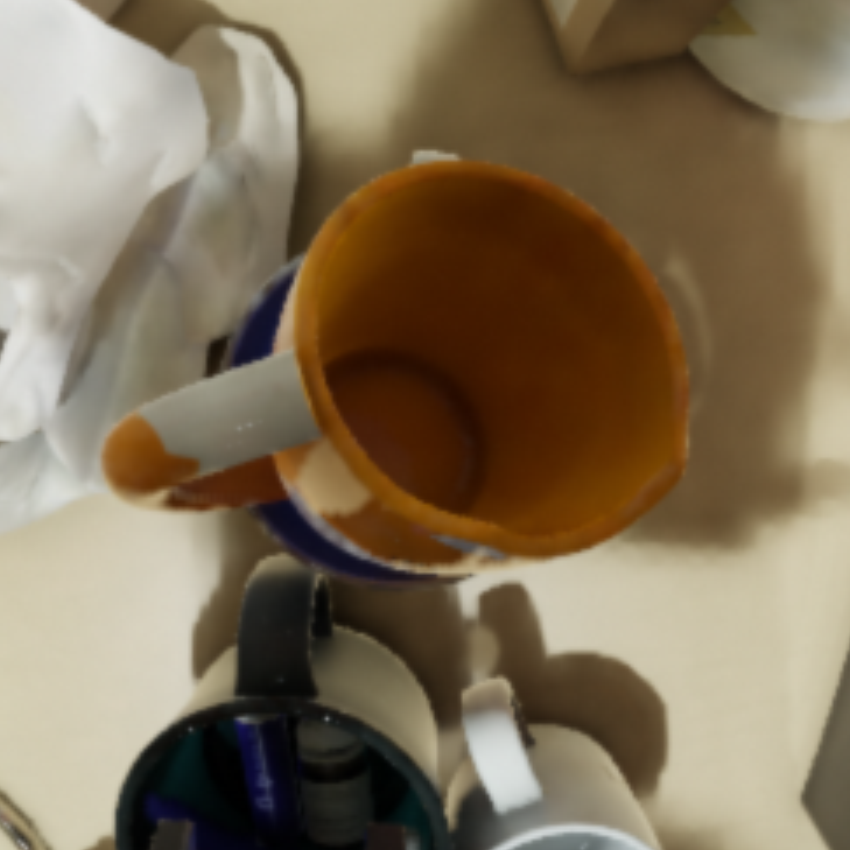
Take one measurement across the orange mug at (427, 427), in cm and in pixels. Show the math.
Actual size ≈ 7.1 cm
Edges: (291, 287), (555, 559)
Size in pixels = √((555 - 291)² + (559 - 287)²) = 379 px
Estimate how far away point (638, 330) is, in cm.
19.3
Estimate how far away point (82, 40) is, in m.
0.217
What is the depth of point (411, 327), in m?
0.246
